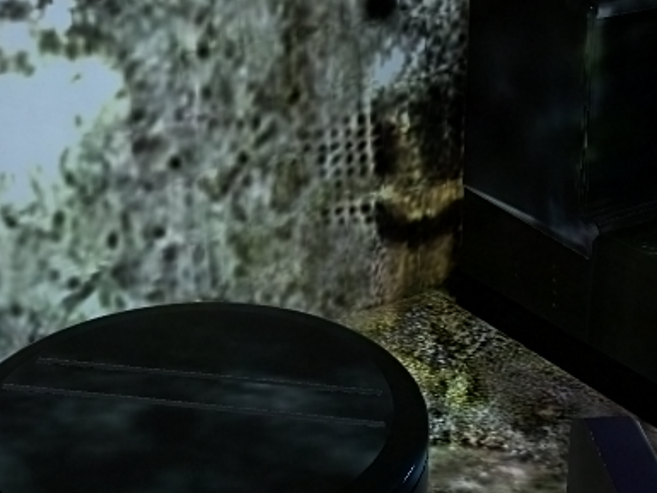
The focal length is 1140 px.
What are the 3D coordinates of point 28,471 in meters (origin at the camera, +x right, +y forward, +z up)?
(-0.031, 0.119, -0.023)

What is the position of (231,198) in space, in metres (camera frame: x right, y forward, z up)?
(-0.039, 0.452, 0.019)

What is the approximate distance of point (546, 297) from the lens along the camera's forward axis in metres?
0.470

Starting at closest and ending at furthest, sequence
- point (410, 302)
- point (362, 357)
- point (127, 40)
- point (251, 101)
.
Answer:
1. point (362, 357)
2. point (127, 40)
3. point (251, 101)
4. point (410, 302)

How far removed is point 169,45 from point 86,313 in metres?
0.107

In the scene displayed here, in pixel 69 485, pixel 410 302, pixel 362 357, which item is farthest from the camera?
pixel 410 302

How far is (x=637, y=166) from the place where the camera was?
1.470 ft

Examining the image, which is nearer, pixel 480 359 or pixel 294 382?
pixel 294 382

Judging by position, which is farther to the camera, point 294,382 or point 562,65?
point 562,65

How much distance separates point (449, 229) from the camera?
0.521 meters

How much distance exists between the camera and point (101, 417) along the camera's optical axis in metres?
0.128

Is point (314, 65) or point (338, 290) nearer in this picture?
point (314, 65)

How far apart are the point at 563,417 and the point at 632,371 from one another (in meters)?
0.033

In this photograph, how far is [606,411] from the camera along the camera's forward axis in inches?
17.13

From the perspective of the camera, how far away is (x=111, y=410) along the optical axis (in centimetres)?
12.9

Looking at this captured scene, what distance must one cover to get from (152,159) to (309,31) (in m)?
0.080

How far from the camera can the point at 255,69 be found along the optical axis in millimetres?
437

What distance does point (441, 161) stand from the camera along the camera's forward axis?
504mm

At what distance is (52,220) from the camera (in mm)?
414

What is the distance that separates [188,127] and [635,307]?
7.09 inches

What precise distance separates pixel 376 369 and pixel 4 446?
0.043 m

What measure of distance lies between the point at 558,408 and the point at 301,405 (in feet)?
1.060

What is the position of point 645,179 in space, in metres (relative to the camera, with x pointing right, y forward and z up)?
(0.125, 0.453, 0.026)
